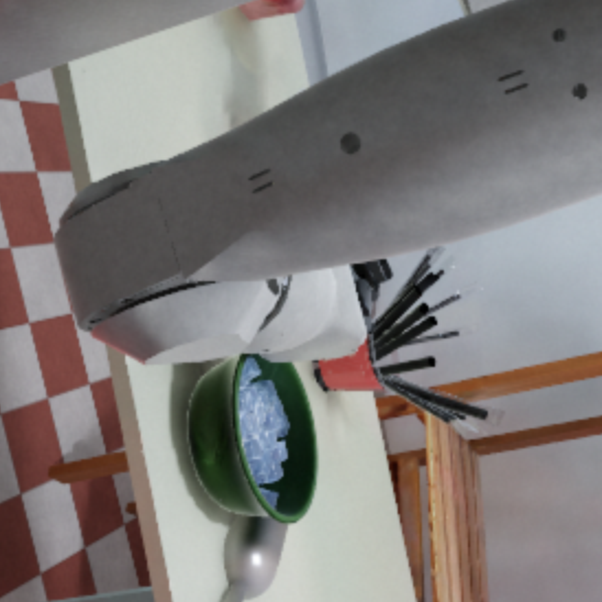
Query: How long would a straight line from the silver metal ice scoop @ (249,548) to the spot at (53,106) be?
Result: around 4.9 ft
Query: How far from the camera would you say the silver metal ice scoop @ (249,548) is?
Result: around 3.5 ft
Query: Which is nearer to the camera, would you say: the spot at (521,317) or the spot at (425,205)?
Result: the spot at (425,205)
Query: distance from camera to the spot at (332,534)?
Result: around 4.3 ft
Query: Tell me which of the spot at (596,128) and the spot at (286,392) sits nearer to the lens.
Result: the spot at (596,128)
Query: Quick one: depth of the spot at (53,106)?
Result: around 7.7 ft
